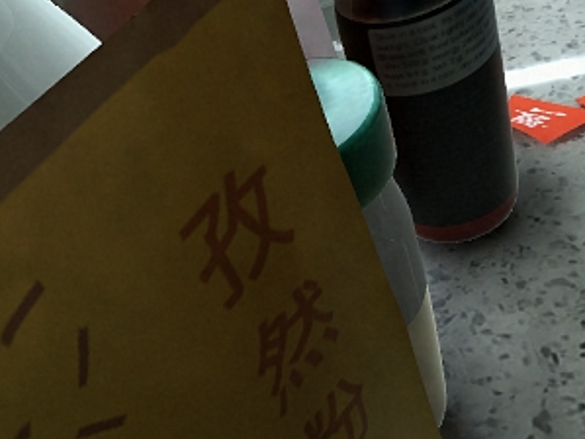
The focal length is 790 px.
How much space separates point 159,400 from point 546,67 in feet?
0.924

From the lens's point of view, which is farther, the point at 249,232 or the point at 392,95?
the point at 392,95

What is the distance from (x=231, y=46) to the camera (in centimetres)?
10.7

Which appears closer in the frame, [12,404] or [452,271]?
[12,404]

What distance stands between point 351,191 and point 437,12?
11.2 cm

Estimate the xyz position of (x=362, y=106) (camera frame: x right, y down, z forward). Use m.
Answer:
(0.014, -0.022, 0.163)

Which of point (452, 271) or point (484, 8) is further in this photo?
point (452, 271)

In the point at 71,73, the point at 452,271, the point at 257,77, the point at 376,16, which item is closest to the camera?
the point at 71,73

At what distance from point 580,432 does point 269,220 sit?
145 mm

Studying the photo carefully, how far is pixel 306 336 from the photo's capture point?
130 mm

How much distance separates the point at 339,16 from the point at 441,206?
0.236 feet

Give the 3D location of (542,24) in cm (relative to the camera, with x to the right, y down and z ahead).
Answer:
(11.0, -8.6, 36.7)

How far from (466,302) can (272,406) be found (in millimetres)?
151

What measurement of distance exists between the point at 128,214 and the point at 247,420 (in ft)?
0.140

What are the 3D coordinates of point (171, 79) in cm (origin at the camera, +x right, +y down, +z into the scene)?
(-1.5, -1.7, 9.9)

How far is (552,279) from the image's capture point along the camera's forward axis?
10.34 inches

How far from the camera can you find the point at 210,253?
0.110 meters

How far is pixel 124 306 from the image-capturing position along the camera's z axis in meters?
0.100

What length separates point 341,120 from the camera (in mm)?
161

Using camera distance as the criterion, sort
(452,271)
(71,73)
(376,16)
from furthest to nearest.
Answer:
(452,271)
(376,16)
(71,73)

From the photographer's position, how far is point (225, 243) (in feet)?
0.368

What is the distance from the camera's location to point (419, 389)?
0.537 ft

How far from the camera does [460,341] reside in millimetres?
254
